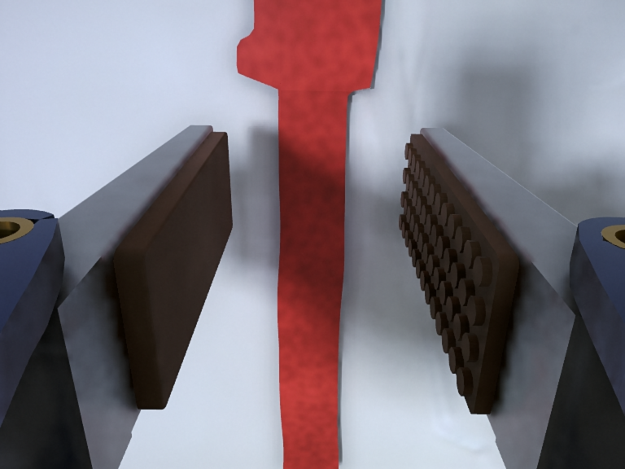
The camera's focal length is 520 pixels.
### To line the tool tip up with the red caliper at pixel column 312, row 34, do you move up or down in the image?
up

### How far is pixel column 280, row 440 from the end effector fingertips, in mm? Leave out the unit.
101

### What's the spacing between the jaw tips and pixel column 442, row 452, in mm? Leave out the unit.
113

### Move the end effector until it points at pixel column 60, row 43 — how far in each direction, sideways and vertical, in mm? Leave out the unit. Count right and up as positive.
-59, 24

